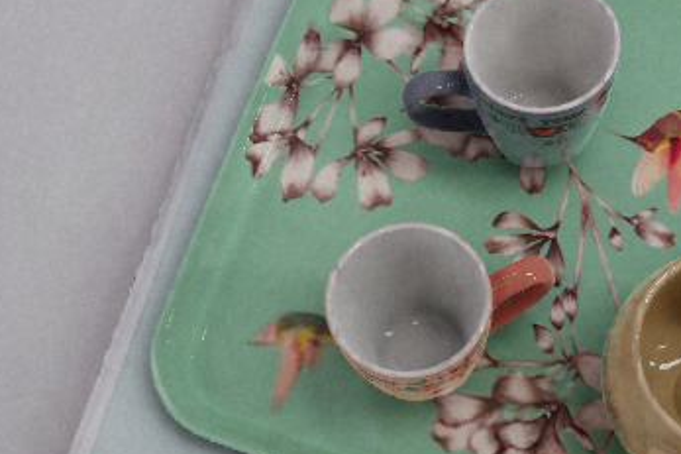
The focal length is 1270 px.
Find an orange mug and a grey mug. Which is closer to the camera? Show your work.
Orange mug: pixel (407, 309), depth ~ 61.4 cm
Grey mug: pixel (542, 113), depth ~ 55.5 cm
Comparison: 55.5 < 61.4
Closer to the camera: grey mug
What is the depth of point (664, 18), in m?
0.659
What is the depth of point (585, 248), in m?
0.623
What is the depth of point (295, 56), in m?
0.679
